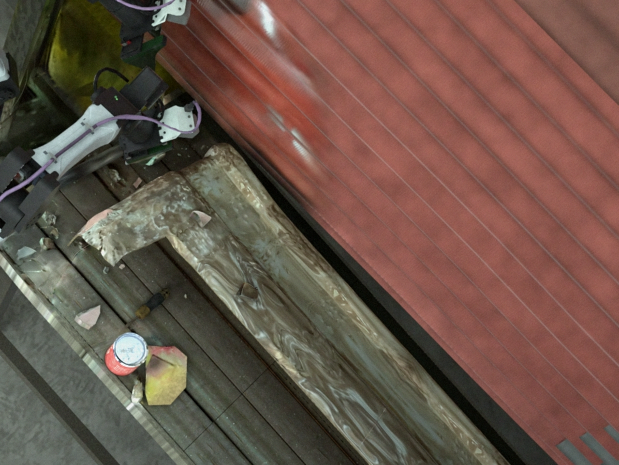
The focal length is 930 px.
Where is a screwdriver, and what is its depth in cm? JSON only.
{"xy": [163, 296], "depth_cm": 198.7}
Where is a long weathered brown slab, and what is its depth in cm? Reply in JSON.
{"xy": [342, 359], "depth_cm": 189.7}
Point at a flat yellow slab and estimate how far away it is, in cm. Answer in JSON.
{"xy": [160, 363], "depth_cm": 193.9}
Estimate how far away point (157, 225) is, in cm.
182.7
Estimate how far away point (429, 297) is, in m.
2.042
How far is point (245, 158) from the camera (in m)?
2.271
